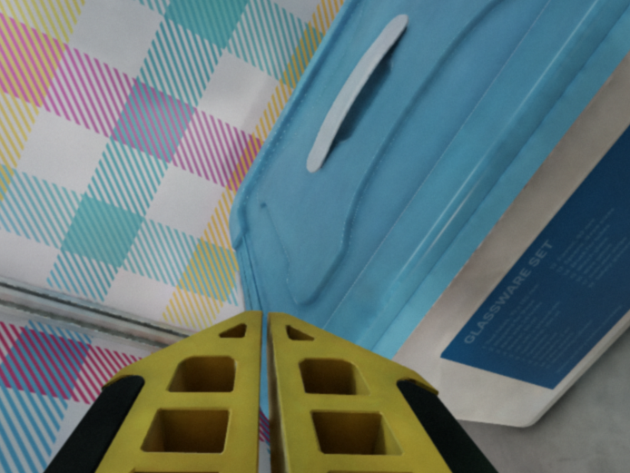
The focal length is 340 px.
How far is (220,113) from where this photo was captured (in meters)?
0.437

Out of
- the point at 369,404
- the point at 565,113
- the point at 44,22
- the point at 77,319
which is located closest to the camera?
the point at 369,404

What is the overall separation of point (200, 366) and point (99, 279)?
51.4 cm

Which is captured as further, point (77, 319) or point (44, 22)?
point (77, 319)

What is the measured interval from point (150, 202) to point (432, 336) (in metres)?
0.409

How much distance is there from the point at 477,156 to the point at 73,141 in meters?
0.465

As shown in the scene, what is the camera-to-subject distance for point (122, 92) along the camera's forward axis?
0.378 metres

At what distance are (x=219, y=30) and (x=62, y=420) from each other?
49.2 centimetres

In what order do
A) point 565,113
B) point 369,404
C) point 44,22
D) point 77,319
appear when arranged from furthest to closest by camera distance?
point 77,319 > point 44,22 > point 565,113 > point 369,404

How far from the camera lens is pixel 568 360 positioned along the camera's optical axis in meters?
0.252

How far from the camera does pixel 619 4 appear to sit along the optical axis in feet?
0.353

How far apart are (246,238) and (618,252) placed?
0.756ft

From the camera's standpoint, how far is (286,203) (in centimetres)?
25.2

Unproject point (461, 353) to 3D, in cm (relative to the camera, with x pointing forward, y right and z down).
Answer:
(21.1, 6.8, 5.1)

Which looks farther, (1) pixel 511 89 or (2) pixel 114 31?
(2) pixel 114 31

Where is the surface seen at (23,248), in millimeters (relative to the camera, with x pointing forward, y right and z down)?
(423, -409, 12)

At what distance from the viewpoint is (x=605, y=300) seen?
0.753 ft

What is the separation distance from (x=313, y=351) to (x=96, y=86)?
1.501ft

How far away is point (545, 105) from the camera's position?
0.119 metres

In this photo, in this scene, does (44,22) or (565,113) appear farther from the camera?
(44,22)

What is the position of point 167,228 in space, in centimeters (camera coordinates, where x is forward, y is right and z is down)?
(48.7, -22.8, -2.0)

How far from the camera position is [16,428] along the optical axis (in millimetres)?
354

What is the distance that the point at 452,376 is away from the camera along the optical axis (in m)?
0.220
